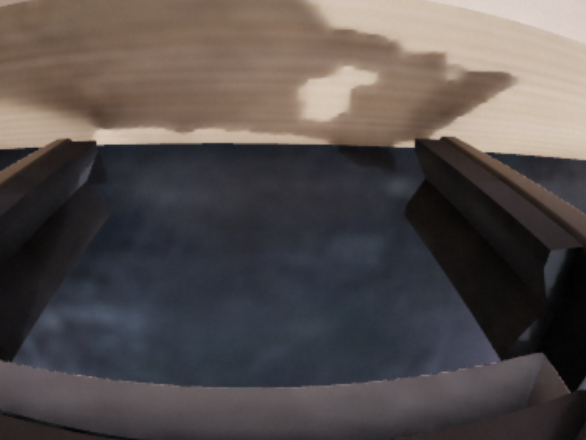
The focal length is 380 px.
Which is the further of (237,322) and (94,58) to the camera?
(237,322)

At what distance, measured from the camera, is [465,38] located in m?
0.062

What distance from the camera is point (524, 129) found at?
0.104 metres

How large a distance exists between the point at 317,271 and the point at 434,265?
0.038 m

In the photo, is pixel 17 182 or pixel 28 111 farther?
pixel 28 111

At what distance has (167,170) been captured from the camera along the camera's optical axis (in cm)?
10.9

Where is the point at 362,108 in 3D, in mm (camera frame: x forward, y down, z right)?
(92, -28, 18)

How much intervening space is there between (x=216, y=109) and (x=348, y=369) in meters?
0.081

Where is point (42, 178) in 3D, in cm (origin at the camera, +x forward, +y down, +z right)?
(6.1, -0.7, -4.8)

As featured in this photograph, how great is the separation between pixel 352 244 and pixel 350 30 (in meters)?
0.066

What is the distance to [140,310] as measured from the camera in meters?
0.101

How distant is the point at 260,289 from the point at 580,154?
139 millimetres

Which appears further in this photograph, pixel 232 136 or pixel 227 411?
pixel 232 136

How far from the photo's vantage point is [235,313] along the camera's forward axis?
4.12 inches

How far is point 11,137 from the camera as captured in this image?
0.094 metres

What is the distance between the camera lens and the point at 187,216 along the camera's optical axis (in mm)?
108

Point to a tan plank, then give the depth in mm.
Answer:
[389,14], 57 mm

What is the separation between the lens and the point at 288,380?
0.338ft
